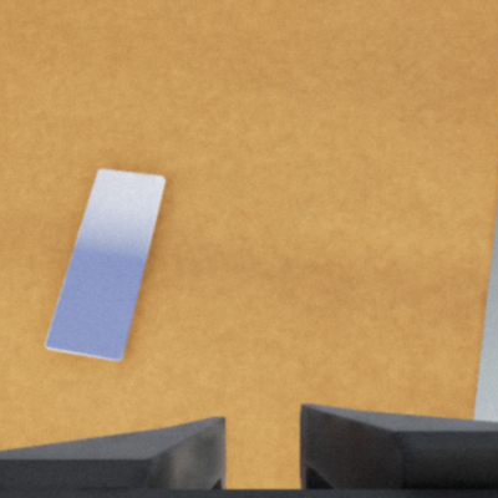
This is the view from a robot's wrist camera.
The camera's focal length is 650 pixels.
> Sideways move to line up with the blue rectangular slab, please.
To be in line with the blue rectangular slab, the fingertips should slide 4.2cm to the left.
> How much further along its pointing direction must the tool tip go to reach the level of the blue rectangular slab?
Looking down the gripper's axis, the fingertips are behind the blue rectangular slab by 7.2cm.
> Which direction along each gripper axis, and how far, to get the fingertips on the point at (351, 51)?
In the end effector's own frame, reaching the point at (351, 51) takes a move of 3.0cm to the right, 8.8cm up and 9.9cm forward.
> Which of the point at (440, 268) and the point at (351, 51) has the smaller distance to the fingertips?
Between the point at (440, 268) and the point at (351, 51), the end effector is closest to the point at (440, 268).
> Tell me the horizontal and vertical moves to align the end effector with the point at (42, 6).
Getting the TCP in line with the point at (42, 6) takes 7.8cm to the left and 10.7cm up.
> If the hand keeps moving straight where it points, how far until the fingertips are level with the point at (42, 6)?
Looking down the gripper's axis, the fingertips are behind the point at (42, 6) by 12.3cm.
